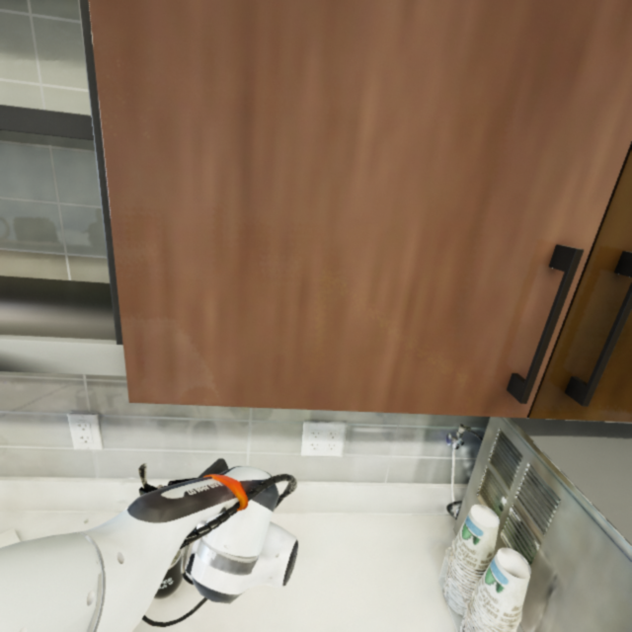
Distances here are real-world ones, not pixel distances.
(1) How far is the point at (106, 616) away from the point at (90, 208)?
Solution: approx. 689mm
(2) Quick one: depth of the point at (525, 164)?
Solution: approx. 413mm
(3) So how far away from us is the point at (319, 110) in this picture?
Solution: approx. 376mm
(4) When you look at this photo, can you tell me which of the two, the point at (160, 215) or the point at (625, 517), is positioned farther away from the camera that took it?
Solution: the point at (625, 517)
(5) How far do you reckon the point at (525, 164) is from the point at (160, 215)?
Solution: approx. 430mm
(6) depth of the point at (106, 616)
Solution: approx. 312mm
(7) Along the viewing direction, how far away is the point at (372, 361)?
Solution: approx. 493mm
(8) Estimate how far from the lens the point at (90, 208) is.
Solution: approx. 716mm
